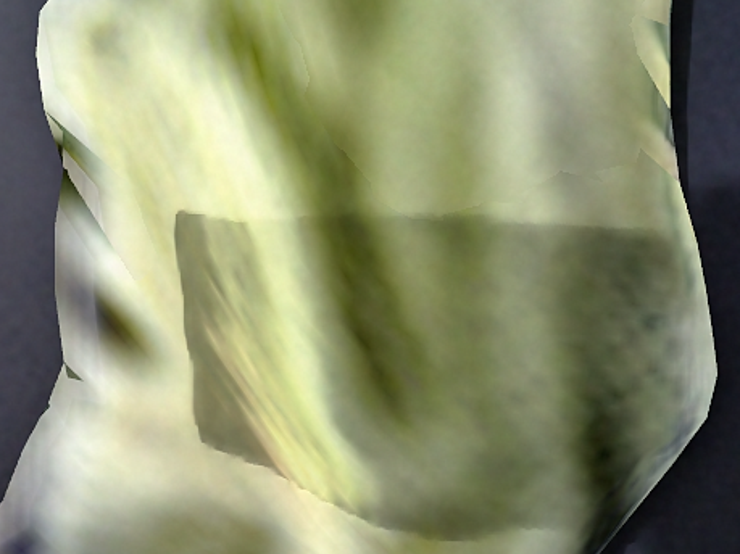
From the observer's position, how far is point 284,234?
0.09m

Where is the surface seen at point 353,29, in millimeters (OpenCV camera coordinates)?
(-1, -22, 94)

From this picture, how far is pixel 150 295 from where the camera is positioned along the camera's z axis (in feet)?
0.33

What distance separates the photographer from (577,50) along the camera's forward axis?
9.3cm

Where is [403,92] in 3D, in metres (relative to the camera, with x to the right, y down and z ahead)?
(0.003, -0.017, 0.095)

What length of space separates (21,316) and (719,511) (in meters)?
0.07

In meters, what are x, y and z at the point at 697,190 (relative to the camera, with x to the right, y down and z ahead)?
(0.031, -0.008, 0.097)

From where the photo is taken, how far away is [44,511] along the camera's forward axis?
0.11m

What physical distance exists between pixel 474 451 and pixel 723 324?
0.03 m

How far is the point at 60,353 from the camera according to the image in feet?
0.35

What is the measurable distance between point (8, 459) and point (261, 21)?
52 millimetres

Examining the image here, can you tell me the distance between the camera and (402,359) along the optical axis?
0.09 meters

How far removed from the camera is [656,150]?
3.73 inches

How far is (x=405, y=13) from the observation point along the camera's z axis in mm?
94

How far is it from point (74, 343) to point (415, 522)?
0.125 ft

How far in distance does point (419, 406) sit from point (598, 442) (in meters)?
0.02

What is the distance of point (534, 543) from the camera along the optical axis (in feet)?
0.31
